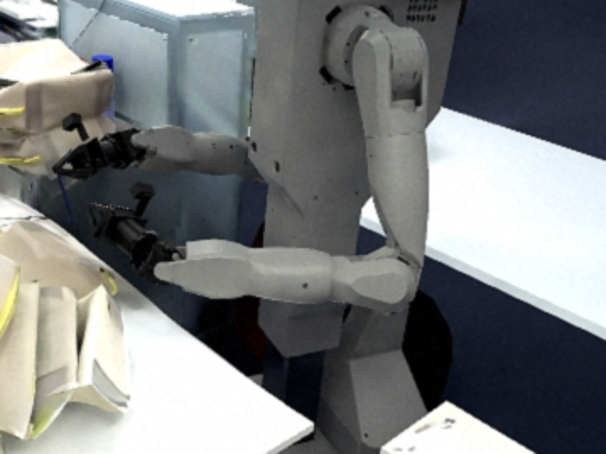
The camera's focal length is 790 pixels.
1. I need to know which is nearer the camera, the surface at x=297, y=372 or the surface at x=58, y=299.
the surface at x=58, y=299
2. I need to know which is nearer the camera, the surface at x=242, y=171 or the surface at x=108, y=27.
the surface at x=242, y=171
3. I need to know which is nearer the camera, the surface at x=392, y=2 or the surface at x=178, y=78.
the surface at x=392, y=2
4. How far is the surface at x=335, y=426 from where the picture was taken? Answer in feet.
6.8 ft
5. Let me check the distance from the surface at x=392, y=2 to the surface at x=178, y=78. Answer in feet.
2.7 ft
